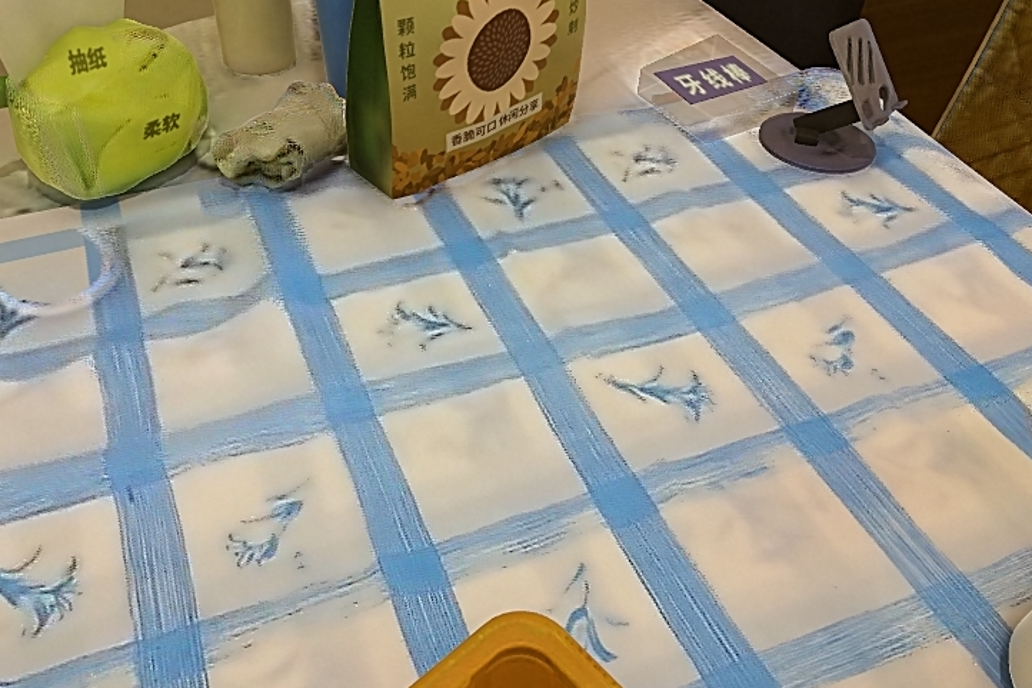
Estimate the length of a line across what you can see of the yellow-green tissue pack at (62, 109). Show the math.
Physical span ≈ 12.7 cm
Opposite edges: (22, 158), (137, 22)
Apparent span = sqrt((137 - 22)^2 + (158 - 22)^2) = 178 px
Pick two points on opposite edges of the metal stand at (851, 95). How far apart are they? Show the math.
Physical span ≈ 10.0 cm
Opposite edges: (799, 167), (881, 56)
Apparent span = sqrt((881 - 799)^2 + (167 - 56)^2) = 138 px
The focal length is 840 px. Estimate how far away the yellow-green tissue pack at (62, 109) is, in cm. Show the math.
Distance from the camera = focal length * physical span / apparent span = 840 * 12.7 / 178 = 59.9 cm
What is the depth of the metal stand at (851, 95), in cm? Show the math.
Distance from the camera = focal length * physical span / apparent span = 840 * 10.0 / 138 = 60.9 cm
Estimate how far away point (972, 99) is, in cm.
101.4
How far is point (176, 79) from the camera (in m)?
0.60
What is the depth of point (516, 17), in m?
0.58
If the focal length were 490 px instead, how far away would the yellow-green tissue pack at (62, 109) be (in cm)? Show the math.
Distance from the camera = focal length * physical span / apparent span = 490 * 12.7 / 178 = 35.0 cm
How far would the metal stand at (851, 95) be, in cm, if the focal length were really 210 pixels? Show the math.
Distance from the camera = focal length * physical span / apparent span = 210 * 10.0 / 138 = 15.2 cm
